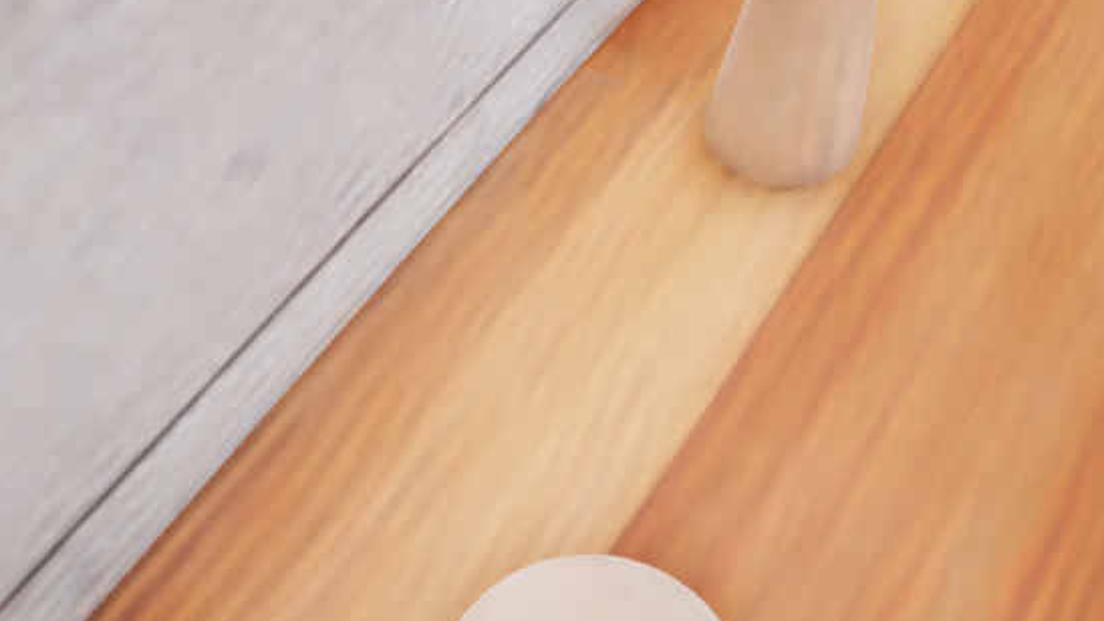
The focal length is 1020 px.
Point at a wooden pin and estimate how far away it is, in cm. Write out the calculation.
Position in the image: (772, 65)
Edges: (723, 62), (865, 86)
Span in the image = sqrt((865 - 723)^2 + (86 - 62)^2) = 144 px
Actual span: about 2.1 cm
Depth = focal length * actual span / span in the image = 1020 * 2.1 / 144 = 14.9 cm
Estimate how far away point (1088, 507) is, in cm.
13.2
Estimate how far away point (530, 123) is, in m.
0.16
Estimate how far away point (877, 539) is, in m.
0.13
